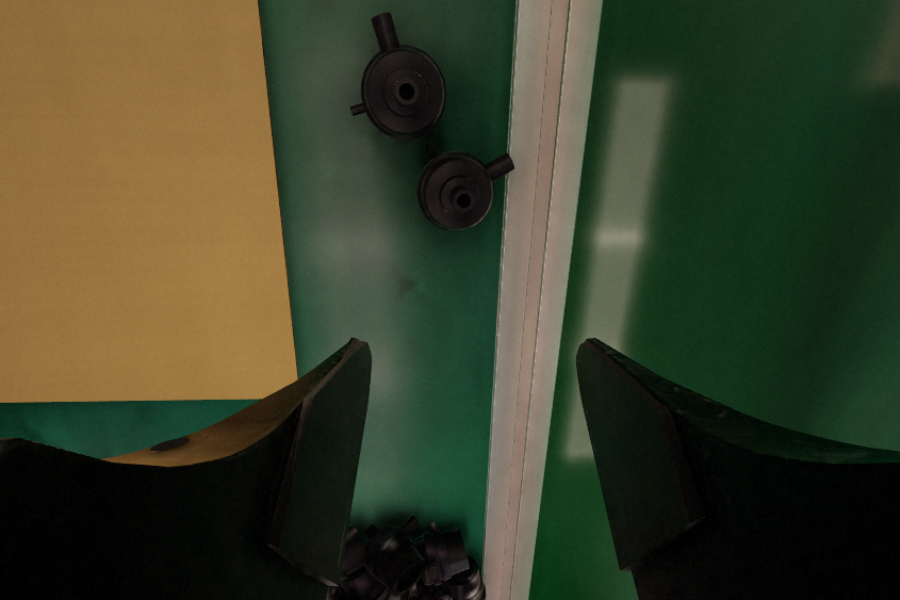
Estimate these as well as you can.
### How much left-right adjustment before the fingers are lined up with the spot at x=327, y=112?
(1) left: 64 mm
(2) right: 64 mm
(1) left: 64 mm

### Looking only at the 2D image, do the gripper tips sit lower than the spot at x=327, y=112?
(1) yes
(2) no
(1) yes

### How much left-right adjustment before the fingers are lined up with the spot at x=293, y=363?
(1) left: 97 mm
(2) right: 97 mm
(1) left: 97 mm

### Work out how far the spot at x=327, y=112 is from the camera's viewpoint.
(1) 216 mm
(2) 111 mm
(1) 216 mm

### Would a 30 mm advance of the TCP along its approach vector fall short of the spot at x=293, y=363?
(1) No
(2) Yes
(2) Yes

